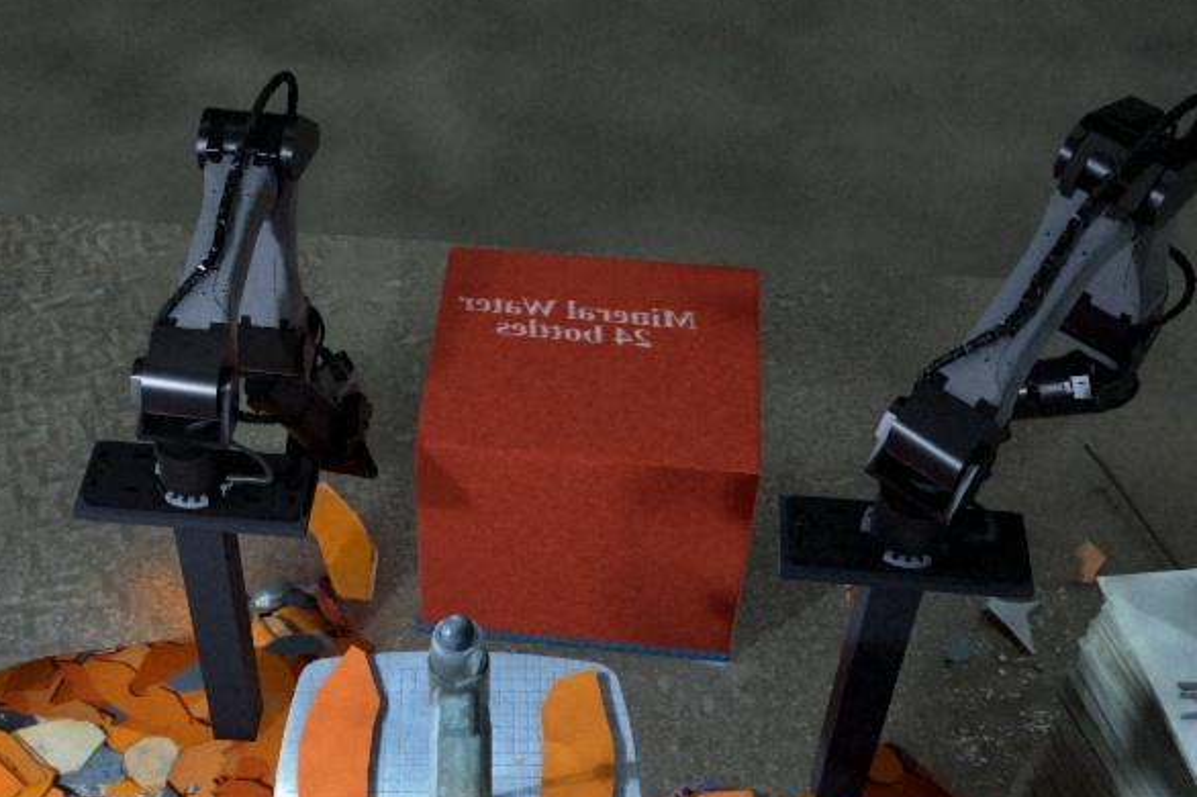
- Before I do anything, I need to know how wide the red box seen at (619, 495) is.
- Just about 0.34 metres.
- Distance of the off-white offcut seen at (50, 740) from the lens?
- 1.84 metres or so.
